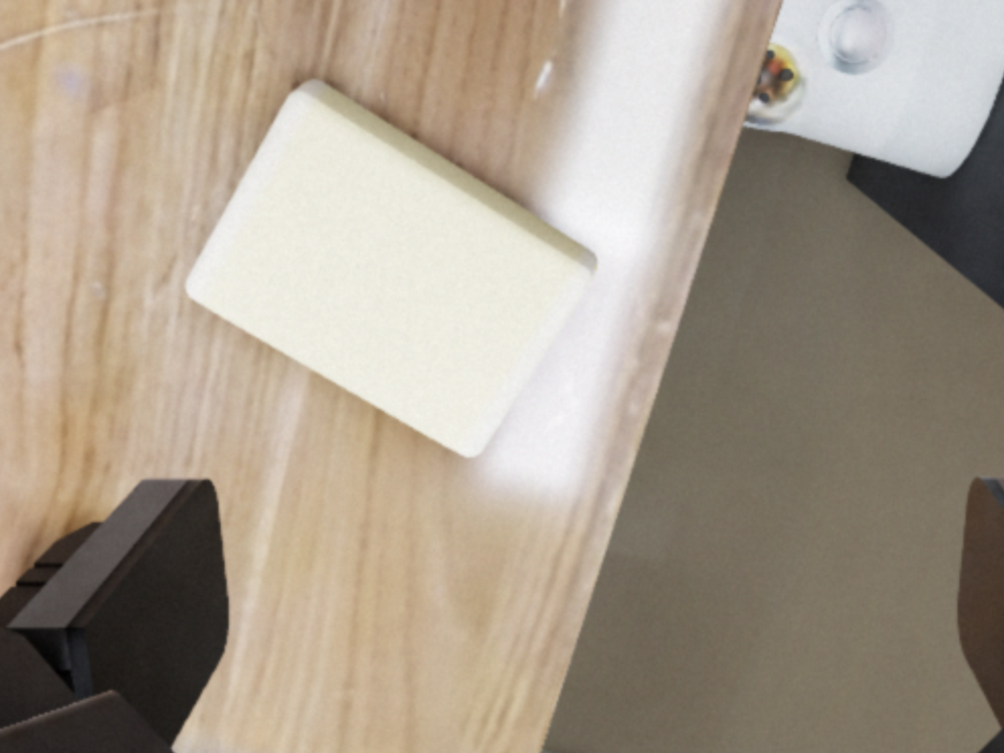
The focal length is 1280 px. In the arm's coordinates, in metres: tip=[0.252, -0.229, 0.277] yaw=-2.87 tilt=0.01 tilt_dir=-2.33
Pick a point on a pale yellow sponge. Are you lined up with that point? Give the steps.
Pale yellow sponge: at (438, 332)
Spot straight below the gripper: (598, 193)
Error right in the picture ≈ -0.049 m
Error up in the picture ≈ -0.039 m
Picture right, in the arm's axes = (cos(yaw), sin(yaw)) = (cos(-2.87), sin(-2.87)) = (-0.963, -0.268)
Picture up, in the arm's axes = (-sin(yaw), cos(yaw)) = (0.268, -0.963)
Move = error right × picture right + error up × picture up = -0.049 × (-0.963, -0.268) + (-0.039) × (0.268, -0.963) = (0.037, 0.051) m
New position = tip + move = (0.252, -0.229) + (0.037, 0.051) = (0.289, -0.178) m
Length of the move = √(0.037² + 0.051²) = 0.063 m
Lined up (within 0.02 m)? 0.063 ≥ 0.02, so no
